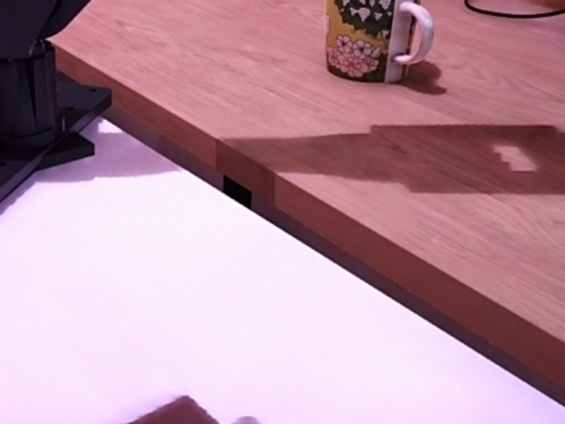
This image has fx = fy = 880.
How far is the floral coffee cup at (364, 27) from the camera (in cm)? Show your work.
Real span ~ 9.4 cm
Edge pixels: (324, 27), (433, 27)
Span in pixels = 433 - 324 = 109 px
Depth = focal length * real span / span in pixels = 880 * 9.4 / 109 = 75.9 cm
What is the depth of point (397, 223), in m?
0.51
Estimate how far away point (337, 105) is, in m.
0.69
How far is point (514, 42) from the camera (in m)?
0.86
